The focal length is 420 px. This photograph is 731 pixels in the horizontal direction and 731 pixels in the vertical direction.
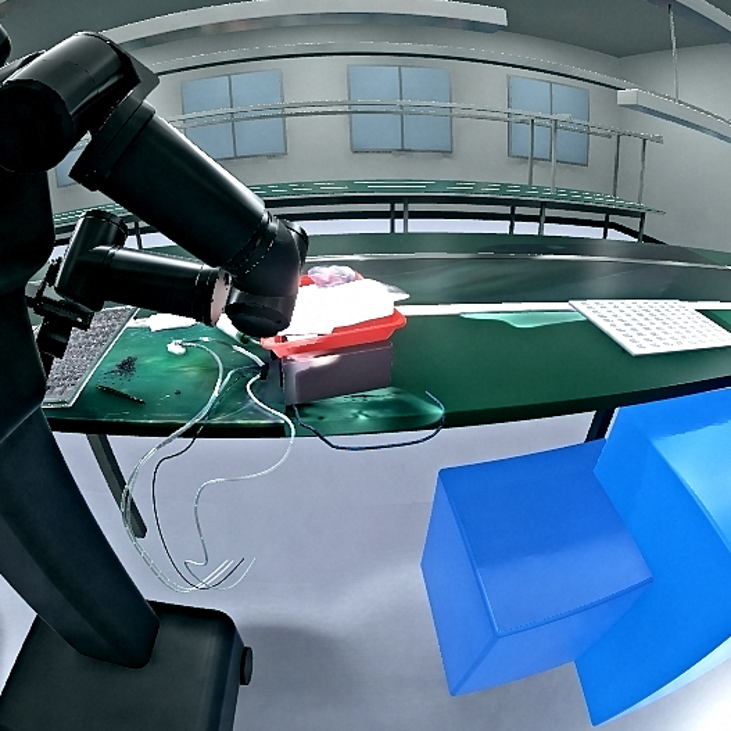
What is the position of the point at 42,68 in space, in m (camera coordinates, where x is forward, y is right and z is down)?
(0.175, -0.223, -0.213)

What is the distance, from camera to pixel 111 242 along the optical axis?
448 mm

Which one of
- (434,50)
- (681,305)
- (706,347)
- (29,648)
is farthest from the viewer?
(434,50)

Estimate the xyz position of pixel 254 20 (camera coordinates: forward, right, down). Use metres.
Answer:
(0.413, -0.133, -0.471)

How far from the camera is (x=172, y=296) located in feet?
1.461

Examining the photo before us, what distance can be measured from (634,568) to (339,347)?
717mm

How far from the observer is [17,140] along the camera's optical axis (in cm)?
19.2

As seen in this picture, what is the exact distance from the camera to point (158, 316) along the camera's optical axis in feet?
2.931

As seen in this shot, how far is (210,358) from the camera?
0.738 m

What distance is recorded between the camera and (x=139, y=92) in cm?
25.4

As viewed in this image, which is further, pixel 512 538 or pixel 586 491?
pixel 586 491

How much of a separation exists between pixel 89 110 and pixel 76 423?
51.4 centimetres

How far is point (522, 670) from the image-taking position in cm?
73.0

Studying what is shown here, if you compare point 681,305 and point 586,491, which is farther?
point 681,305

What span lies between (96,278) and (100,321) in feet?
1.801

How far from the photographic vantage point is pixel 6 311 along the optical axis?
0.991 feet

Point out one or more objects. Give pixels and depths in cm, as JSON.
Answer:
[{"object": "blue box", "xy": [506, 565], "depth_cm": 68.9}, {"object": "dark grey box", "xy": [300, 384], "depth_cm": 60.3}]

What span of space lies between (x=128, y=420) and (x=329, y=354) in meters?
0.328
